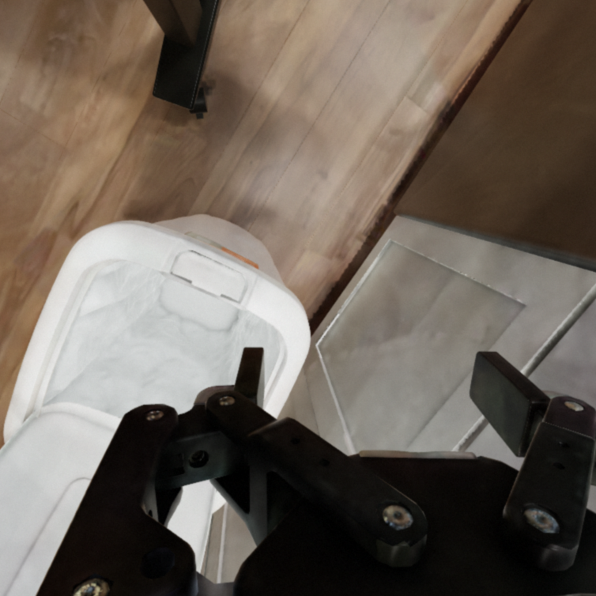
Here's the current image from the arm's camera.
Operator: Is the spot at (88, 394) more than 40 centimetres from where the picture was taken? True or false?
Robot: true
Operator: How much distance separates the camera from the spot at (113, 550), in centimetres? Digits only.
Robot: 6.8
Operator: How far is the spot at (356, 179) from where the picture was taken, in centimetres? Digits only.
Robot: 100.7
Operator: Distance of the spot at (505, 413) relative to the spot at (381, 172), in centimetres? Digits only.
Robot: 95.5
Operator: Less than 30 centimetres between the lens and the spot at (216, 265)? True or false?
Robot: false
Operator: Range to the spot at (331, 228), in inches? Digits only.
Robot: 40.9
